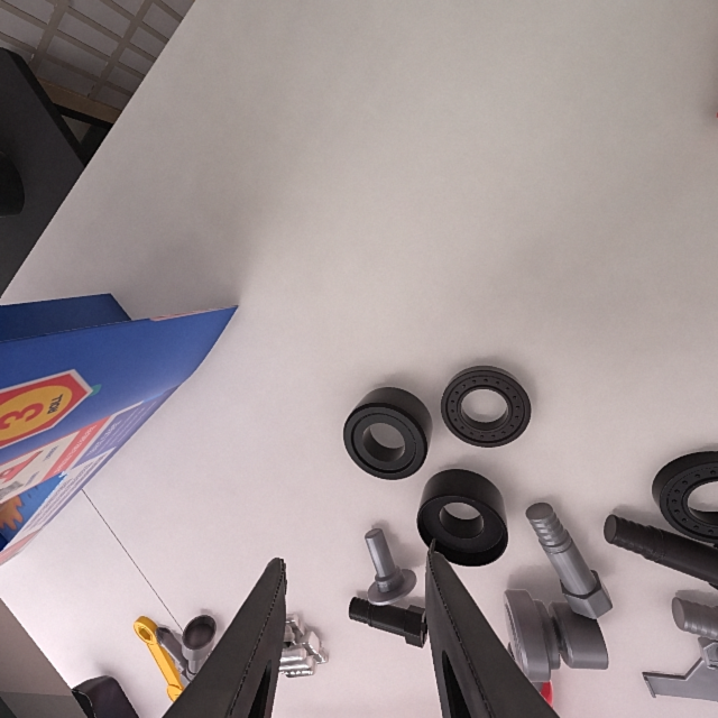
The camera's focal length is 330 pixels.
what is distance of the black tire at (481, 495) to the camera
approx. 16.2 cm
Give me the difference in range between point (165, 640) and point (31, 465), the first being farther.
approx. 17.1 cm
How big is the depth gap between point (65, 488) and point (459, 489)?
approx. 11.2 cm
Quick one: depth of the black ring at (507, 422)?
approx. 15.7 cm
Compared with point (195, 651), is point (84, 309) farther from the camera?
no
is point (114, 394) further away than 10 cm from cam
yes
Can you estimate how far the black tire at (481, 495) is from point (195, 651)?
approx. 31.2 cm
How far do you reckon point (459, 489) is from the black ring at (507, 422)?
approx. 4.2 cm
